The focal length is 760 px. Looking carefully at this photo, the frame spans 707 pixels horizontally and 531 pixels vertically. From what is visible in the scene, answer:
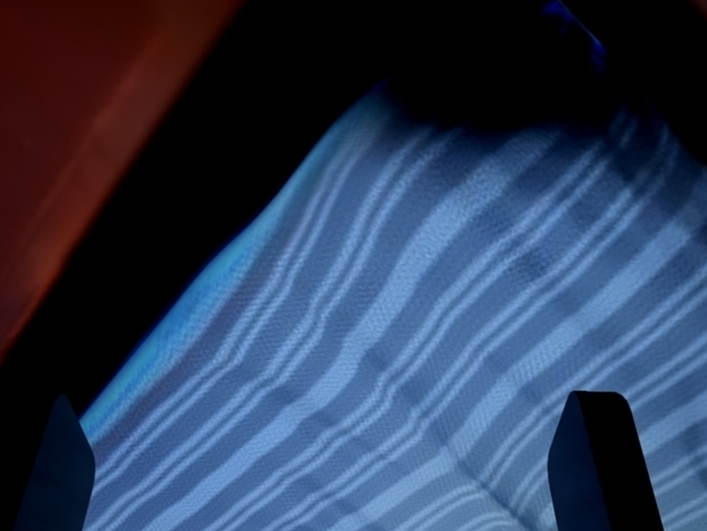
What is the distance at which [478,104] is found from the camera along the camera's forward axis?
42.8cm

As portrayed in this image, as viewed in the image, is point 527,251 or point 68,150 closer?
point 527,251

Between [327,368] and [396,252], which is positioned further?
[327,368]

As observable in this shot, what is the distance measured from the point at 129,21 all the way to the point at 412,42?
1.614 feet

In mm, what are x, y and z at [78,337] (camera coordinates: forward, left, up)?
(1111, 399, -104)

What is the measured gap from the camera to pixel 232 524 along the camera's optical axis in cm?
61.3

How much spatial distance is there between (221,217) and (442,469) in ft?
1.734

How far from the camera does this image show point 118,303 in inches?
42.00

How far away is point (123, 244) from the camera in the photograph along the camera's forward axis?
39.88 inches

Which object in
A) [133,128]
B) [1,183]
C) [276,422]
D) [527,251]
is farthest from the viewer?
[1,183]

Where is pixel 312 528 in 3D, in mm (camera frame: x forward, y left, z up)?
(601, 32, -207)

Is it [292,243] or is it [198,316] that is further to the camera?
[198,316]

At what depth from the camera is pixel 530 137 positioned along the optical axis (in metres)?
0.428

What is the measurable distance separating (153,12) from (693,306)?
64.6 centimetres

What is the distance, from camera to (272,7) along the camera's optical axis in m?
0.821

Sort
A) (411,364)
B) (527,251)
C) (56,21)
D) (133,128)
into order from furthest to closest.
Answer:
1. (133,128)
2. (56,21)
3. (411,364)
4. (527,251)

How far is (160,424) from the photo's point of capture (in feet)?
1.844

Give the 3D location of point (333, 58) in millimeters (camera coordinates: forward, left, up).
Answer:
(841, 22, 228)

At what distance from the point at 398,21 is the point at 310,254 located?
428 mm

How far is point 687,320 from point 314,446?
26.8 centimetres

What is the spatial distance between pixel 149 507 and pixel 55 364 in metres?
0.595

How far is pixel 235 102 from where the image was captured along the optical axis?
2.903ft

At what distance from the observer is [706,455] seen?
0.502m
